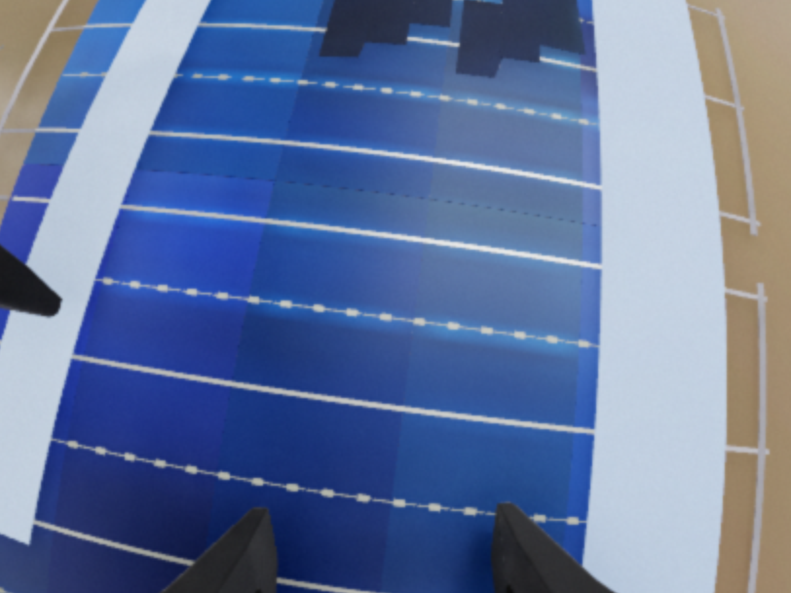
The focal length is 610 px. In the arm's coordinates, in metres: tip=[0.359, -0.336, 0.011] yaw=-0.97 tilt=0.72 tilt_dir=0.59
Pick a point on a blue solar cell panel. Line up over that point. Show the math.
Blue solar cell panel: at (336, 375)
Going straight down, the gripper lands at: (383, 531)
Offset right in the picture ≈ -0.008 m
Offset up in the picture ≈ 0.030 m
Picture right, in the arm's axes = (cos(yaw), sin(yaw)) = (cos(-0.97), sin(-0.97)) = (0.565, -0.825)
Picture up, in the arm's axes = (-sin(yaw), cos(yaw)) = (0.825, 0.565)
Move = offset right × picture right + offset up × picture up = -0.008 × (0.565, -0.825) + 0.030 × (0.825, 0.565) = (0.020, 0.024) m
New position = tip + move = (0.359, -0.336) + (0.020, 0.024) = (0.379, -0.312) m
Length of the move = √(0.020² + 0.024²) = 0.031 m
Already lined up (within 0.02 m)? 0.031 ≥ 0.02, so no
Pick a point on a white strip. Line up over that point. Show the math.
White strip: at (682, 352)
Going straight down, the gripper lands at: (383, 531)
Offset right in the picture ≈ 0.065 m
Offset up in the picture ≈ 0.033 m
Picture right, in the arm's axes = (cos(yaw), sin(yaw)) = (cos(-0.97), sin(-0.97)) = (0.565, -0.825)
Picture up, in the arm's axes = (-sin(yaw), cos(yaw)) = (0.825, 0.565)
Move = offset right × picture right + offset up × picture up = 0.065 × (0.565, -0.825) + 0.033 × (0.825, 0.565) = (0.064, -0.035) m
New position = tip + move = (0.359, -0.336) + (0.064, -0.035) = (0.423, -0.371) m
Length of the move = √(0.064² + (-0.035)²) = 0.073 m
Already lined up (within 0.02 m)? 0.073 ≥ 0.02, so no
